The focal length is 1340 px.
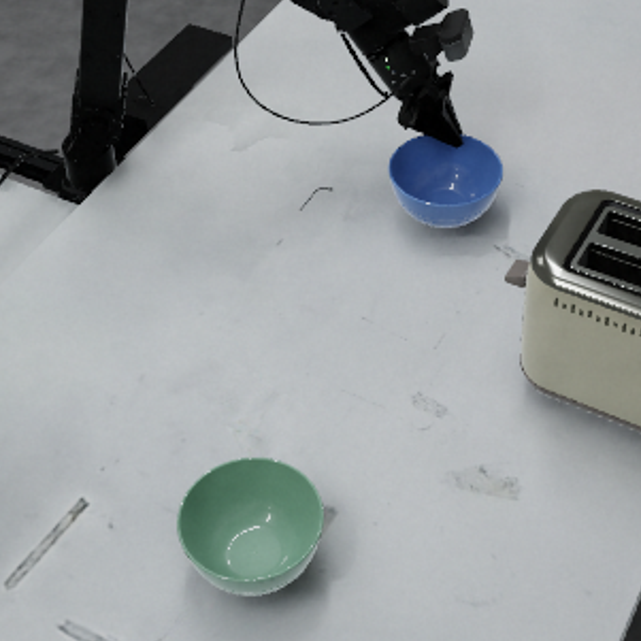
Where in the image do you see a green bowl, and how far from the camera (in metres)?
(269,539), 1.259 metres

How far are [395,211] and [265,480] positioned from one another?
0.429m

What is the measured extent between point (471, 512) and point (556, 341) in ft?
0.583

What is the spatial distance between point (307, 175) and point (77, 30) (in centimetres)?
171.3

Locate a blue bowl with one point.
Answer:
[424, 171]

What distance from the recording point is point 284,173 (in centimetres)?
162.0

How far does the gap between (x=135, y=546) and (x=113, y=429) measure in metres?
0.141

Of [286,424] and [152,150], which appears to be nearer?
[286,424]

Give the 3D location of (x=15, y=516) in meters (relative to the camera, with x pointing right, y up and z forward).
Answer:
(-0.288, -0.184, 1.297)

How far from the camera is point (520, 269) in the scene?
1.308 metres

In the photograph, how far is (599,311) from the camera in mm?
1224

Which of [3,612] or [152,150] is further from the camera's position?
[152,150]

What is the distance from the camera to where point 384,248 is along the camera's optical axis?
5.003 ft

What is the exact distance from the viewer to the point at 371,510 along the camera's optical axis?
4.219 feet

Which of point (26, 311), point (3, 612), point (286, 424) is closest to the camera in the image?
point (3, 612)

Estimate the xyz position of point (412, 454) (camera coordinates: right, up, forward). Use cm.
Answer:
(8.9, -12.9, 132.7)

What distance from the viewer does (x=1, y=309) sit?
1.483m

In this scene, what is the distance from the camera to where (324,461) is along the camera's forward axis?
132.6 centimetres

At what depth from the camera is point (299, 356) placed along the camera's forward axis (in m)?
1.419
